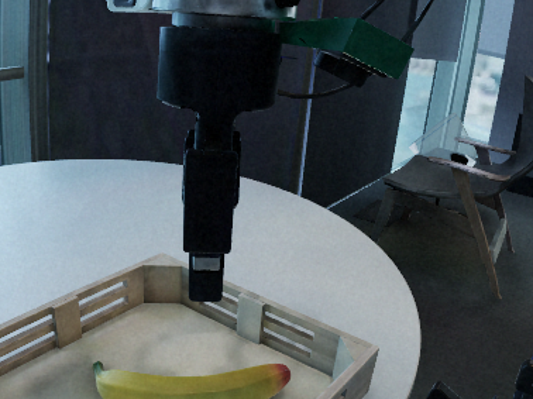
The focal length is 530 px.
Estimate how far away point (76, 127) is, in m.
1.377
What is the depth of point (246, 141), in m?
2.183
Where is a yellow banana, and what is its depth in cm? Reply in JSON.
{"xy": [165, 398], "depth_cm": 41.8}
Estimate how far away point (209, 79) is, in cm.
27.6
